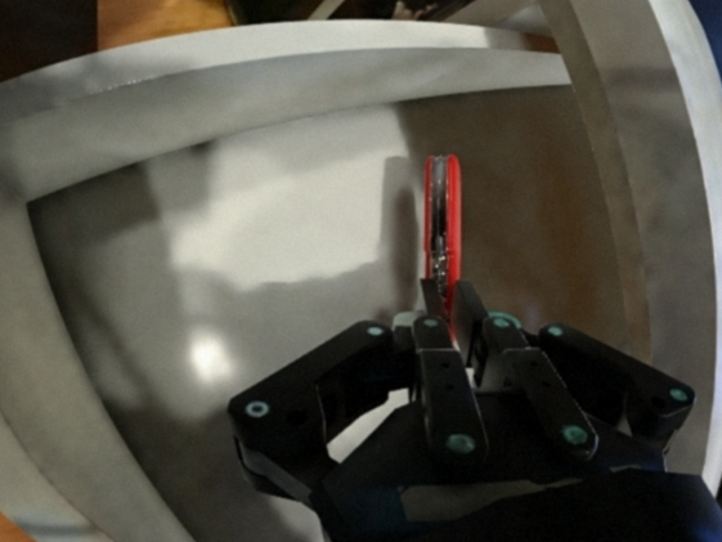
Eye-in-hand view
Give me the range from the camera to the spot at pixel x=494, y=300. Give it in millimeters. 247 millimeters
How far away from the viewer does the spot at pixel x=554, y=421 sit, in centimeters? 7.5 centimeters
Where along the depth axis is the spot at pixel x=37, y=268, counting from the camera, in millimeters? 107 millimeters
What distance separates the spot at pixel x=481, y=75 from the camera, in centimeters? 19.9 centimeters
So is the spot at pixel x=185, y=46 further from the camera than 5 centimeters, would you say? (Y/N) Y
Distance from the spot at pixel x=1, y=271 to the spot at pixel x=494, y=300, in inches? 9.9 inches
